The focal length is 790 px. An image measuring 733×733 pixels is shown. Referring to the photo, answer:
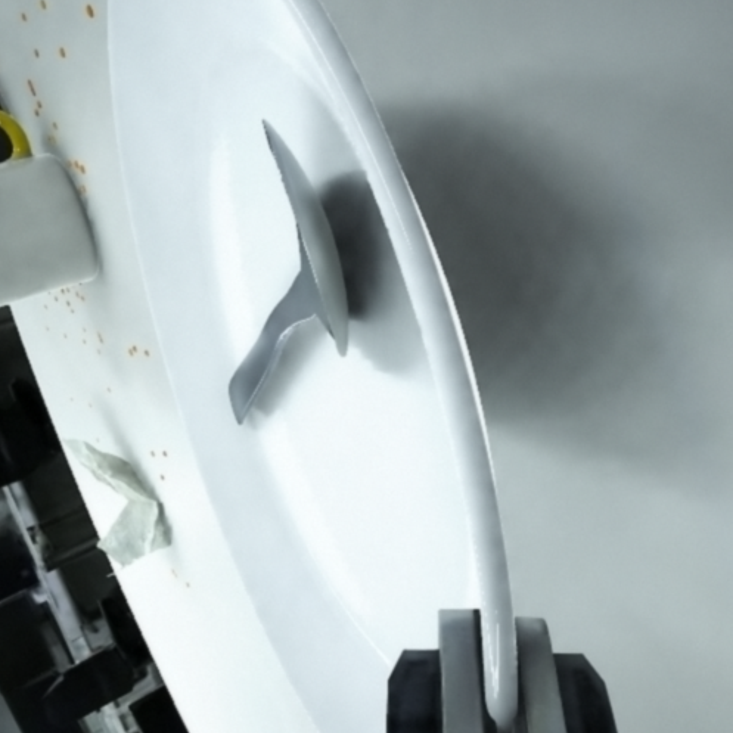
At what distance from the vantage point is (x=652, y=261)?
0.14m

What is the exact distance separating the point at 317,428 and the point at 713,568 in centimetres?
8.9

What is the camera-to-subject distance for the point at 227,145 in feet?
0.60

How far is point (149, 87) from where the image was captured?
0.20 metres

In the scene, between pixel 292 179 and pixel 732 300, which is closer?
pixel 292 179

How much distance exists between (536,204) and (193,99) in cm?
8.4

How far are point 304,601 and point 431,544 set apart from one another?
0.296 ft

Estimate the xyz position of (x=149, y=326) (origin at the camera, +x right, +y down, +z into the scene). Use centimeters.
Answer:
(-12.5, -2.3, 46.4)

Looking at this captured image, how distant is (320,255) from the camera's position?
106mm

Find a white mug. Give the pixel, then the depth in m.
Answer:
(40, 245), 0.476 m

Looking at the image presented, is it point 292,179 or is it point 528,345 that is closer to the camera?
point 292,179

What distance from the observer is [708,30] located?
0.12 meters

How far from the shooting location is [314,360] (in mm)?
169

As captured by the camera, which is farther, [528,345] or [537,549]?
[537,549]

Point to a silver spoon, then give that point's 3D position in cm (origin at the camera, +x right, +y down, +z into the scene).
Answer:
(319, 248), at (-0.6, -1.6, 10.6)

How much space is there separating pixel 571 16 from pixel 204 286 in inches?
5.11

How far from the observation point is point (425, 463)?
131 millimetres

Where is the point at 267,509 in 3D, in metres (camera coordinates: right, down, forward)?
(-0.029, 0.042, 0.234)

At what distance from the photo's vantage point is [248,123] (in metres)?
0.17
